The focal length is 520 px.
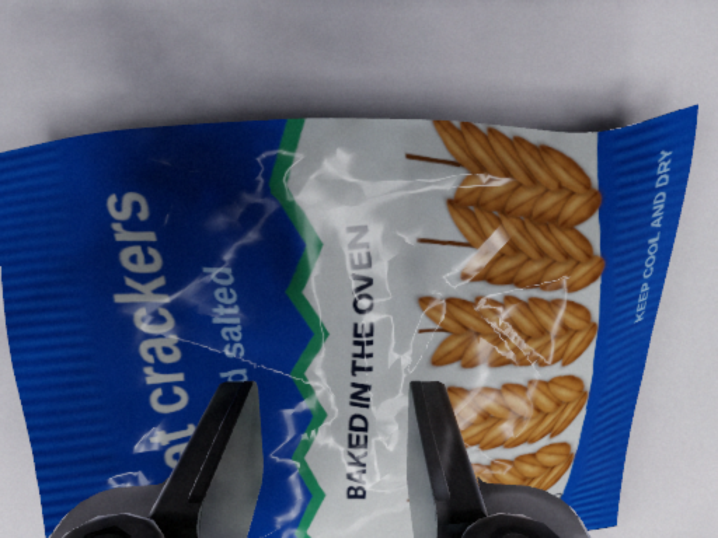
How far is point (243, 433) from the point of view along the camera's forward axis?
8.6cm

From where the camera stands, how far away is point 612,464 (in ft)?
0.540

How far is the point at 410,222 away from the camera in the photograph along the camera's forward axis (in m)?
0.138

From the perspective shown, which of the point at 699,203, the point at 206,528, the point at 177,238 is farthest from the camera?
the point at 699,203

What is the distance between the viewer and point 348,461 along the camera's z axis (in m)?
0.150

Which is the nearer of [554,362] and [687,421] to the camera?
[554,362]

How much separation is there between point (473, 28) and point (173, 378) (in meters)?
0.127

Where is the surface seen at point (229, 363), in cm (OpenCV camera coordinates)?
(-3.5, 2.6, 14.2)

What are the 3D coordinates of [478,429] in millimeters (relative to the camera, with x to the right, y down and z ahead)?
(34, 45, 146)

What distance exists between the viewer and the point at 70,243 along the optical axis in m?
0.131

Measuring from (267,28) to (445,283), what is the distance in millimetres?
88

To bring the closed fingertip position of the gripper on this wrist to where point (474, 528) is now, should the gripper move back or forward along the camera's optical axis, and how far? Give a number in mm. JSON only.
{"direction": "back", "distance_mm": 44}

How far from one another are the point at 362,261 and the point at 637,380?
9.2cm

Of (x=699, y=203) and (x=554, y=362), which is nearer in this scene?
(x=554, y=362)

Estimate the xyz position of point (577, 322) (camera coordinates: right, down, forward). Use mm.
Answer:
(58, 14, 139)

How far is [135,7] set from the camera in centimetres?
14.6

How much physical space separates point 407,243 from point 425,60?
0.055m

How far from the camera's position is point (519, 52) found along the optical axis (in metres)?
0.151

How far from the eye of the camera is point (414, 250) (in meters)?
0.140

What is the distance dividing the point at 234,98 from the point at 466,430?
116mm

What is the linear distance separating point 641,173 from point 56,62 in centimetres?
16.5

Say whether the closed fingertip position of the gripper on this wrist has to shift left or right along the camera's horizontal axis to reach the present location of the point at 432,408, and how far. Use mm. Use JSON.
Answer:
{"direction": "right", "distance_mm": 17}

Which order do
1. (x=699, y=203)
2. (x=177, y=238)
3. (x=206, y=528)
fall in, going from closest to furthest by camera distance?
(x=206, y=528), (x=177, y=238), (x=699, y=203)

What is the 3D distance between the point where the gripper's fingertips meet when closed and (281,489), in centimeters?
5.8

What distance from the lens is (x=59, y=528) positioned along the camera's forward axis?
6.4 cm

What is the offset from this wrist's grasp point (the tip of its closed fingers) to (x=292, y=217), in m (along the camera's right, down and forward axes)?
(-0.013, -0.043, 0.039)

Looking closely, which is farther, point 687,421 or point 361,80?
point 687,421
